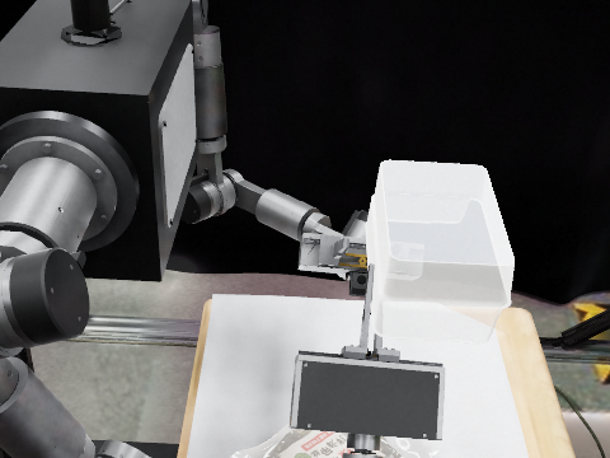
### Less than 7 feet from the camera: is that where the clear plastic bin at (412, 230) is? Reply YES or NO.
YES

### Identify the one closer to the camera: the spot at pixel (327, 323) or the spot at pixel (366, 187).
the spot at pixel (327, 323)

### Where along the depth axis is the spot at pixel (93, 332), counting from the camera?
around 8.0 feet

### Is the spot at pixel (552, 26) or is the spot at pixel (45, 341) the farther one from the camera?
the spot at pixel (552, 26)

